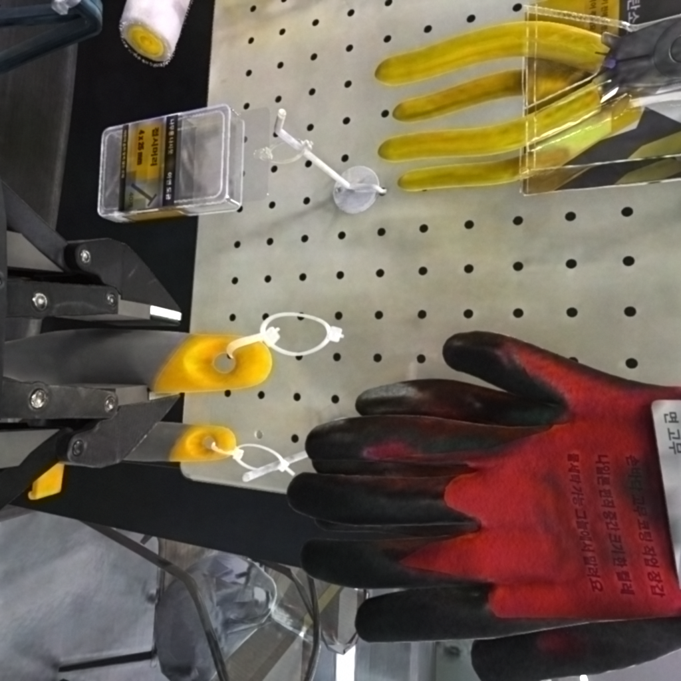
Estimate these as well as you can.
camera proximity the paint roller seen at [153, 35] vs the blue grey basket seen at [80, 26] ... the blue grey basket
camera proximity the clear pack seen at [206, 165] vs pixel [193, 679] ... the clear pack seen at [206, 165]
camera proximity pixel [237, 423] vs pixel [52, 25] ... pixel [237, 423]
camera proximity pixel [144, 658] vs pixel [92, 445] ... pixel [92, 445]
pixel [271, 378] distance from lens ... 11.9 in
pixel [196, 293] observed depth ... 13.1 in
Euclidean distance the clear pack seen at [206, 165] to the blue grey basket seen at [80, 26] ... 5.1 in
